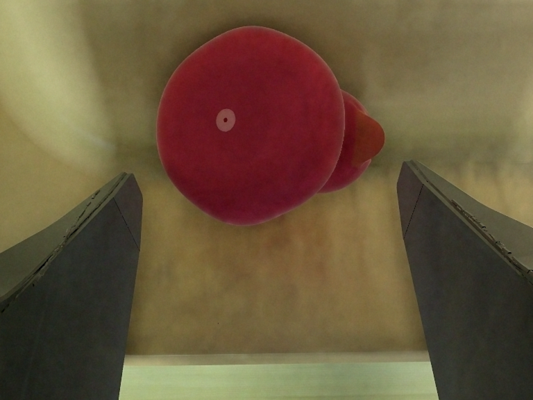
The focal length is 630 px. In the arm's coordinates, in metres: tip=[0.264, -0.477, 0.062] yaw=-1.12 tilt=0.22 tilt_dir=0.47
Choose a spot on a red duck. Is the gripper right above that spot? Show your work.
Red duck: pixel (268, 92)
Spot straight below the gripper: (265, 102)
Offset right in the image ≈ 0.001 m
Offset up in the image ≈ 0.018 m
Image right, in the arm's axes = (cos(yaw), sin(yaw)) = (cos(-1.12), sin(-1.12)) = (0.436, -0.900)
Image up, in the arm's axes = (-sin(yaw), cos(yaw)) = (0.900, 0.436)
Move = offset right × image right + offset up × image up = 0.001 × (0.436, -0.900) + 0.018 × (0.900, 0.436) = (0.017, 0.007) m
New position = tip + move = (0.264, -0.477) + (0.017, 0.007) = (0.281, -0.470) m
Distance to move = √(0.017² + 0.007²) = 0.018 m
Lined up (within 0.02 m)? 0.018 < 0.02, so yes
